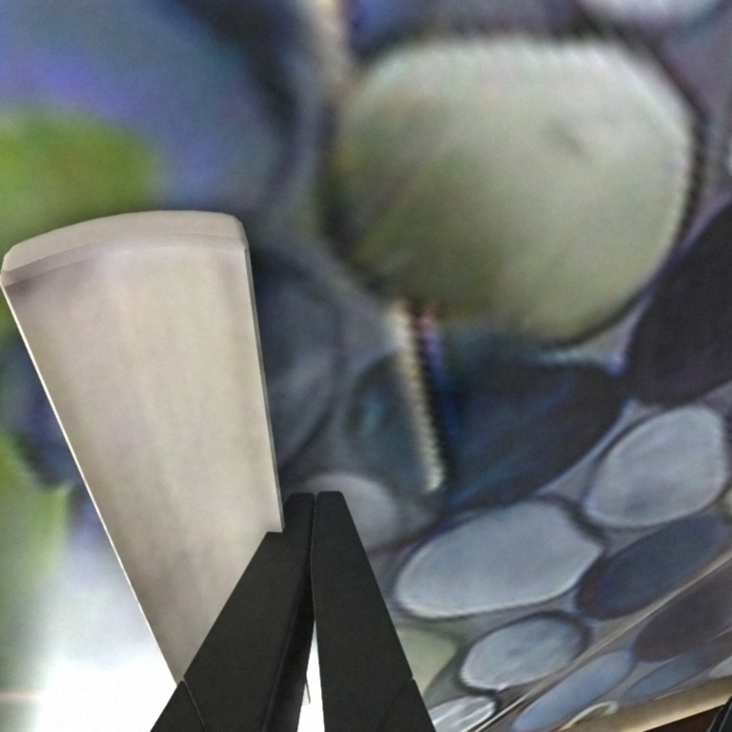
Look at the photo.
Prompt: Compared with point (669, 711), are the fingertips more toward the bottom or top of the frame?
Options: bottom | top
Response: top

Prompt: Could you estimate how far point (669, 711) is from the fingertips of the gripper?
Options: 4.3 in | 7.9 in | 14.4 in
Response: 7.9 in

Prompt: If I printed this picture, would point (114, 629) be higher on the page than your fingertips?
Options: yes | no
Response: no

